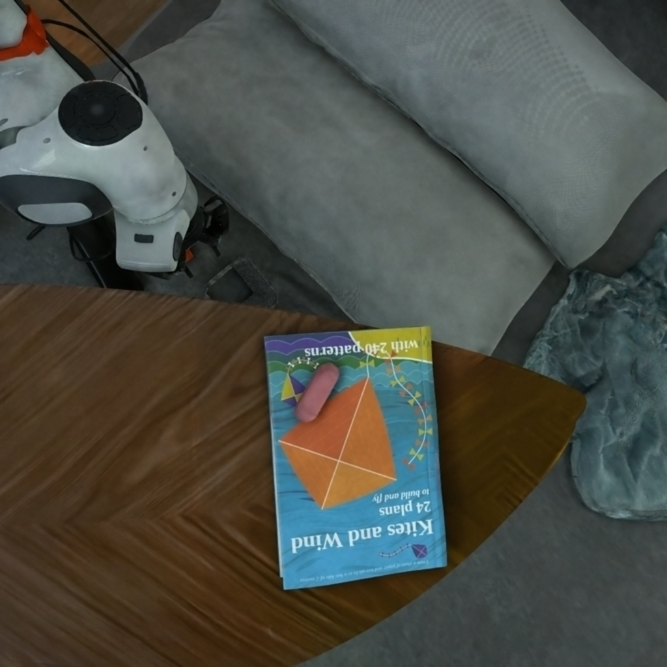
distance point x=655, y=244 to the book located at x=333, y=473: 98.7cm
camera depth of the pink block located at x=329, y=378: 55.2cm
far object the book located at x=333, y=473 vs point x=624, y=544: Point x=624, y=544
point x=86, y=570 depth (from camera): 54.9cm
